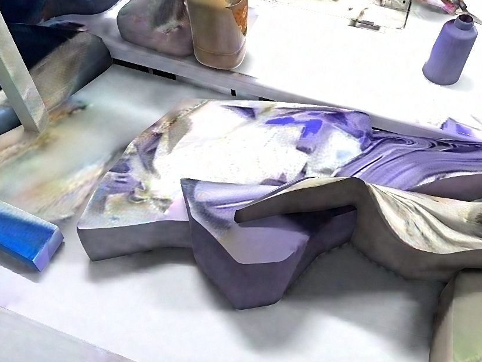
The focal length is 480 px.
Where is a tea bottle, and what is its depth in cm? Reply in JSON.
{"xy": [224, 18], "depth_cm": 74.1}
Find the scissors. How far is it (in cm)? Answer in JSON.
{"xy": [457, 0], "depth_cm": 94.9}
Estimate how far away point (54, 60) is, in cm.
82.2
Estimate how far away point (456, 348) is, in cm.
51.3
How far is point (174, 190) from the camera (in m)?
0.657
